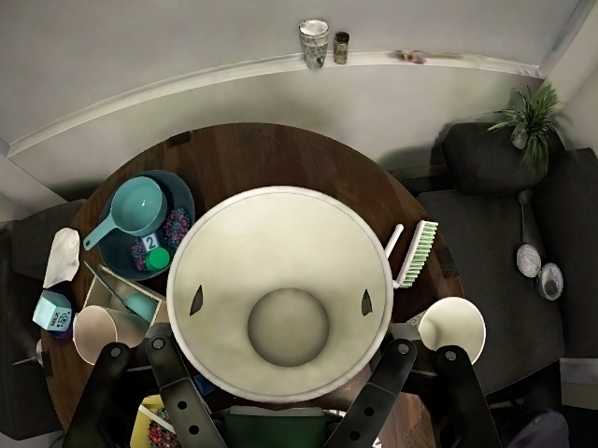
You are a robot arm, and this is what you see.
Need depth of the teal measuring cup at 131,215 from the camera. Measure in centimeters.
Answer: 42.8 centimeters
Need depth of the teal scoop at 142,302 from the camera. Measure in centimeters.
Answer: 34.9 centimeters
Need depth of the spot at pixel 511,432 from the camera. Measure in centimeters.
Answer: 76.9 centimeters
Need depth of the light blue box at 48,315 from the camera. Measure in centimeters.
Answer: 33.8 centimeters
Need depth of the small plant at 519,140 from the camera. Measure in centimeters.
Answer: 96.9 centimeters
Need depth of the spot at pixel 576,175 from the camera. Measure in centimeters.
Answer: 84.1 centimeters
